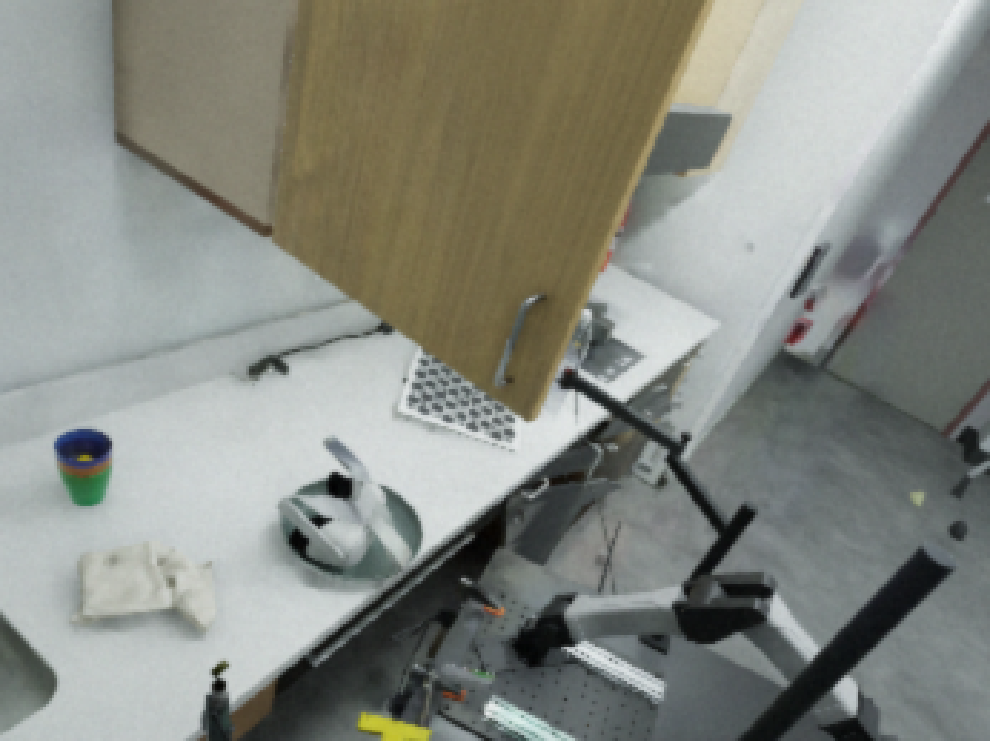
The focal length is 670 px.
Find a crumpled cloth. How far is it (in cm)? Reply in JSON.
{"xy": [158, 590], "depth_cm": 96.5}
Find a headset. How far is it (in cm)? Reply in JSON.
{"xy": [339, 545], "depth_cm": 108.6}
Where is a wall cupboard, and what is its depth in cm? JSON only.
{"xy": [233, 75], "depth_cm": 83.0}
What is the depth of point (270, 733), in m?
1.757
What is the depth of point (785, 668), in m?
0.932
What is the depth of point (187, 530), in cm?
110.7
